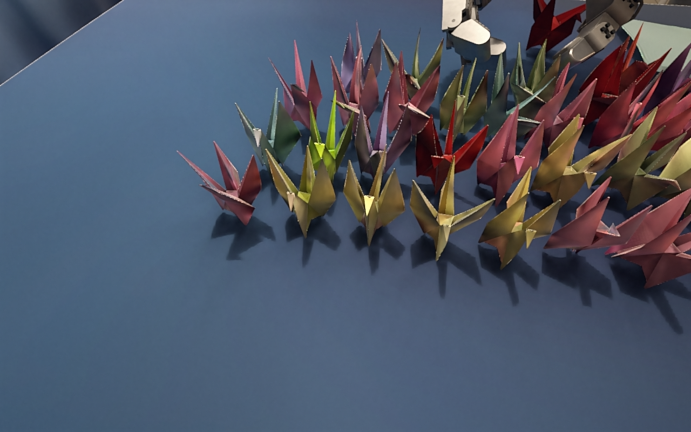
Operator: Between point (135, 248) and point (419, 126), what's closest to the camera?
Robot: point (135, 248)
Operator: How distant is point (141, 283) from point (135, 248), in centimeters?
Robot: 3.2 cm
Operator: Estimate how far from the lens point (532, 264) is. Answer in centimeters.
Robot: 24.3 cm
Operator: Range to point (565, 294), in centimeters?
Robot: 22.9 cm
